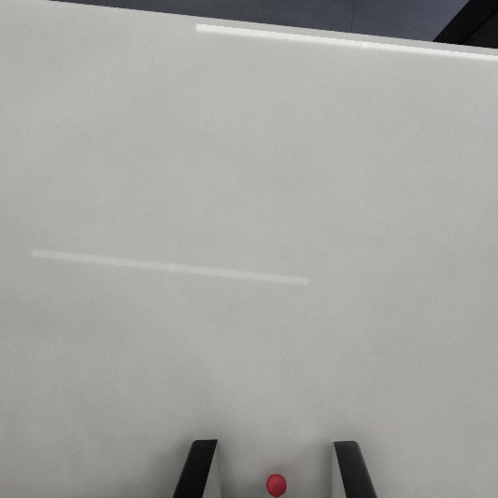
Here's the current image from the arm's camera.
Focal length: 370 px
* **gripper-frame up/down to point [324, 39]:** 11 centimetres up
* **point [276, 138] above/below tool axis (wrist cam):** 8 centimetres up
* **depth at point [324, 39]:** 10 centimetres
